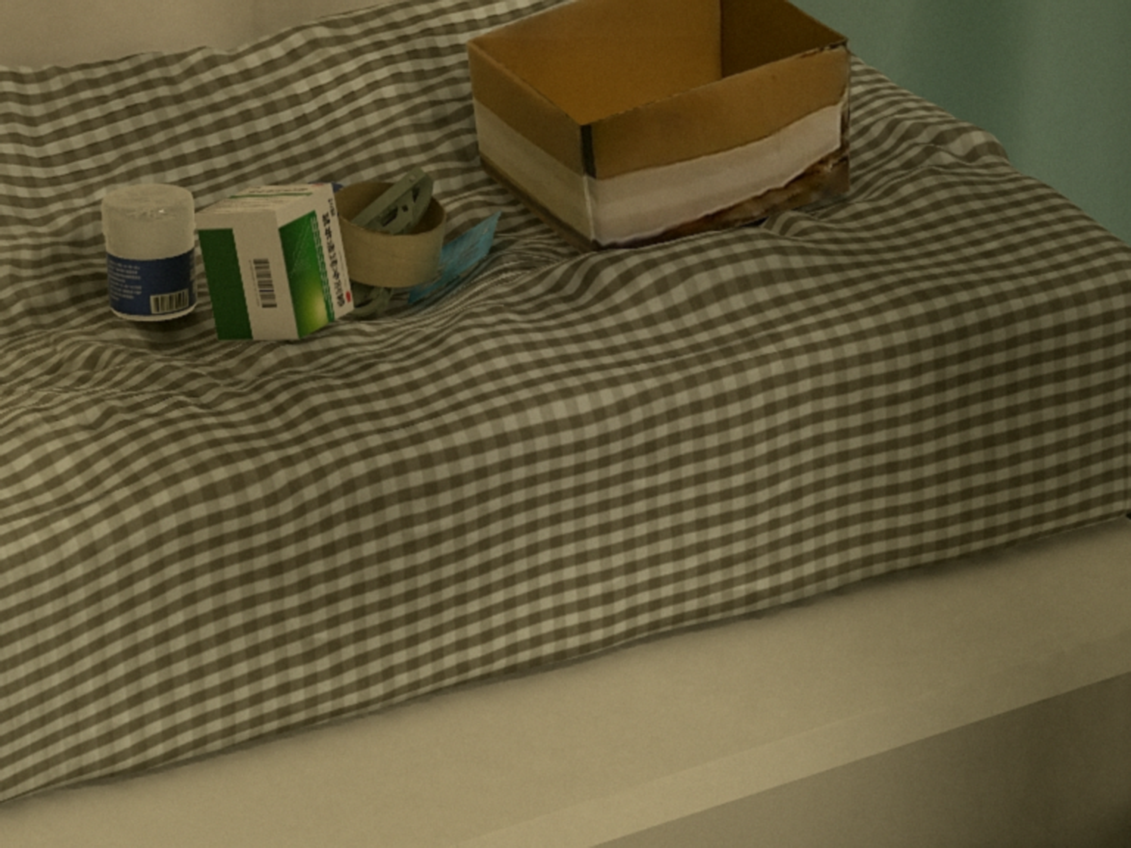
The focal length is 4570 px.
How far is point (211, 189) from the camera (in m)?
3.285
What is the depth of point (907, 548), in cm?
312.1
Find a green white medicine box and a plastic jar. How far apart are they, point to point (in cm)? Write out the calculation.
Green white medicine box: at (271, 237), depth ≈ 302.2 cm
Plastic jar: at (153, 234), depth ≈ 310.3 cm
Gap across the image ≈ 8.5 cm
Depth gap = 310.3 - 302.2 = 8.1 cm
Straight-line distance = √(gap across the image² + depth gap²) = √(8.5² + 8.1²) = 11.7 cm
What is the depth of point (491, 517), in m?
2.958
